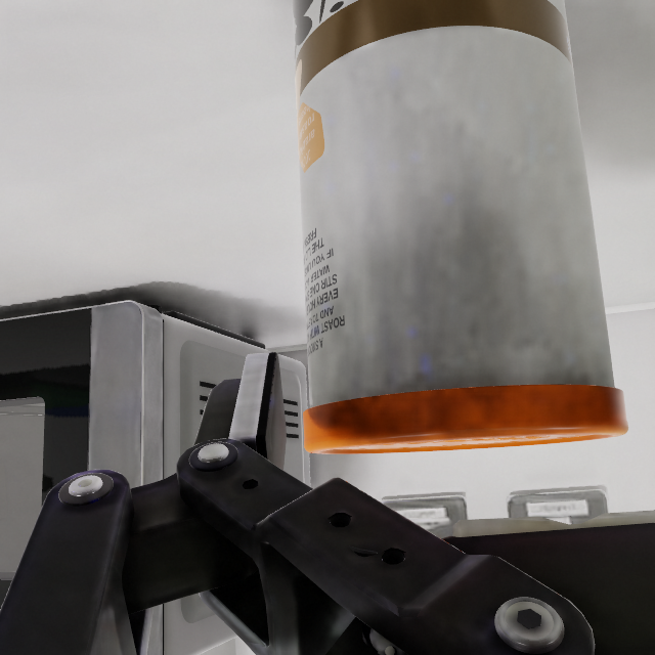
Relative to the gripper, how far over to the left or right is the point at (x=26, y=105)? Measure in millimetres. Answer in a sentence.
Taken left-right from the claw, the point at (x=26, y=105) is located 142 millimeters left.
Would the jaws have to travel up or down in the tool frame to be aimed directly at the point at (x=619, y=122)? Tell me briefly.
Move the gripper up.
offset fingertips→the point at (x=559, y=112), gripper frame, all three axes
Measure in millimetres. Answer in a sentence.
My fingers reach the point at (x=559, y=112) once I move 20 millimeters right, 53 millimeters up and 16 millimeters forward.
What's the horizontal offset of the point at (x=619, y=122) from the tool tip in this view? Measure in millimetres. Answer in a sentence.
The lateral offset of the point at (x=619, y=122) from the gripper fingertips is 91 millimeters right.
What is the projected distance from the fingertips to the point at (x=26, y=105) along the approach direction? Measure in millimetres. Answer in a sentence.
For the fingertips to be even with the point at (x=26, y=105), the arm must advance 125 millimeters.
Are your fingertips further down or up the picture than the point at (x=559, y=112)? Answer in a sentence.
The fingertips are further down in the picture.
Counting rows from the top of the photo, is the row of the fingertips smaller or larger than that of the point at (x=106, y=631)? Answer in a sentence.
The row number is smaller for the fingertips.
